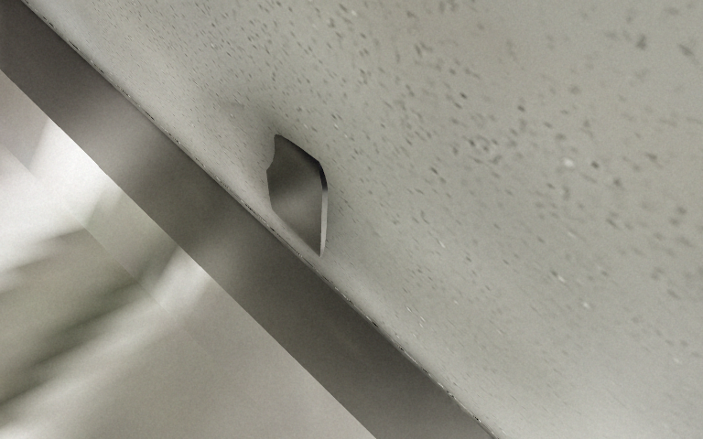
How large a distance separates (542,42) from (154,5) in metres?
0.354

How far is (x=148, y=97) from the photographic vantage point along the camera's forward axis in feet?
2.296

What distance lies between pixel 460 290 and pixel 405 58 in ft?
0.663

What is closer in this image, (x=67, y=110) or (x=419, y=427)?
(x=419, y=427)

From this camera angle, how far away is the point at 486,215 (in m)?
0.324

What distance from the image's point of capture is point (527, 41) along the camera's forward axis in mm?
215

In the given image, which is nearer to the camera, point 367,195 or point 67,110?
point 367,195

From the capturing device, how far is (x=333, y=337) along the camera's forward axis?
93.4 centimetres

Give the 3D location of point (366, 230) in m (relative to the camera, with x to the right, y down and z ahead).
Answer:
(0.012, 0.008, 0.480)

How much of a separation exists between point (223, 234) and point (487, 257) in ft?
2.314

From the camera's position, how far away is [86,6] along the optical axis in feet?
2.018

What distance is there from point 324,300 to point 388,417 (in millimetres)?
442

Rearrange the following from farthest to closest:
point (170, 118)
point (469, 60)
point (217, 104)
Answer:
point (170, 118)
point (217, 104)
point (469, 60)

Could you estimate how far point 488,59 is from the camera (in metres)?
0.236

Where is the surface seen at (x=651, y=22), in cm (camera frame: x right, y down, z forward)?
(8.7, -5.7, 17.5)

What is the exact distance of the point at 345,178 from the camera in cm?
43.5

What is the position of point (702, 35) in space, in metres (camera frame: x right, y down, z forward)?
(0.097, -0.051, 0.166)

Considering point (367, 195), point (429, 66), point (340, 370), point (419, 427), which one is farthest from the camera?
point (340, 370)

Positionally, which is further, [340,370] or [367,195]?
[340,370]

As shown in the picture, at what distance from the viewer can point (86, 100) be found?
104.4cm

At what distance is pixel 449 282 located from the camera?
0.431 m

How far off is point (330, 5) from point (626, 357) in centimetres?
24.0

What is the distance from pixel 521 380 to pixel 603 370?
12.1 centimetres
